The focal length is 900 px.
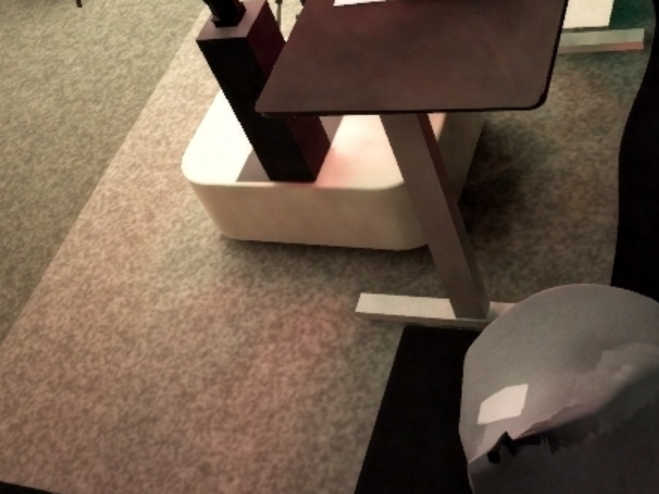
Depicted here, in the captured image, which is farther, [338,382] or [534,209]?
[534,209]

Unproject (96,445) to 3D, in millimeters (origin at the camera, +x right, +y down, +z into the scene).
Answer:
(-637, 543, 2459)

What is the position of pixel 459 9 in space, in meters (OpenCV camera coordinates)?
(0.270, -0.493, 1.847)

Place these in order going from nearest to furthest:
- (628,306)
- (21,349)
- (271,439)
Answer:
1. (628,306)
2. (271,439)
3. (21,349)

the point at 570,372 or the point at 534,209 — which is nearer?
the point at 570,372

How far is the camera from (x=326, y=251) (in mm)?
2644

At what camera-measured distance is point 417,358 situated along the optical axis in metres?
1.976

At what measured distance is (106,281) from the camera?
286.6 cm

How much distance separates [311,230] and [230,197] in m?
0.250

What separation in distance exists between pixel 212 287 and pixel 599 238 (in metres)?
1.120

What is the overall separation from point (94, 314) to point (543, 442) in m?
1.687

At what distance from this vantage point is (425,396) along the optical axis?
1.911m

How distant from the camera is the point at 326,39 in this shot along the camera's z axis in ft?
6.335

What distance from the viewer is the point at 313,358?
2412 millimetres

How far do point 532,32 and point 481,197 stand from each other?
2.955 feet

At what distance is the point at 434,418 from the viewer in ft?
6.140

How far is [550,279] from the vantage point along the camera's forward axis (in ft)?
7.647
